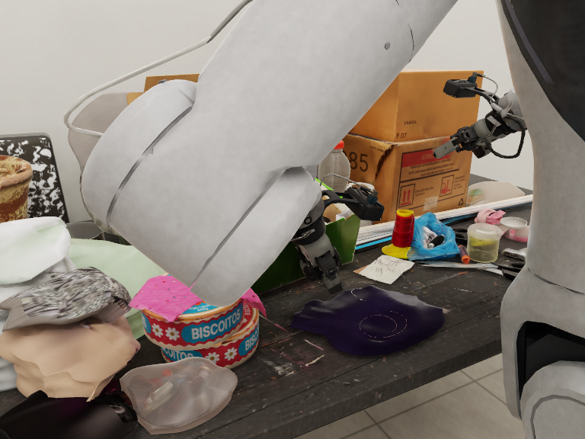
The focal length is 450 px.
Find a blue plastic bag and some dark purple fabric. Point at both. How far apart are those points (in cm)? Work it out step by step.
Blue plastic bag: at (432, 221), depth ≈ 98.1 cm
Dark purple fabric: at (368, 321), depth ≈ 68.1 cm
Offset across the image ≈ 24.1 cm
Depth offset = 98.1 - 68.1 = 30.0 cm
Distance = sqrt(offset across the image^2 + depth offset^2) = sqrt(24.1^2 + 30.0^2) = 38.5 cm
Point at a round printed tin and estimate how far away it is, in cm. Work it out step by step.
Pixel: (222, 325)
Edge pixels: (144, 332), (243, 321)
Apparent span = sqrt((243 - 144)^2 + (332 - 321)^2) = 100 px
Physical span ≈ 12.3 cm
Distance from the camera = focal length * physical span / apparent span = 450 * 12.3 / 100 = 55.4 cm
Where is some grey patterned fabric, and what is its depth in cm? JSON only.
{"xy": [46, 303], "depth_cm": 54.1}
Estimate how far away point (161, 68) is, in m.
1.113
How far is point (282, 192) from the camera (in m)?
0.238
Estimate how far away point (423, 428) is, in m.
1.453
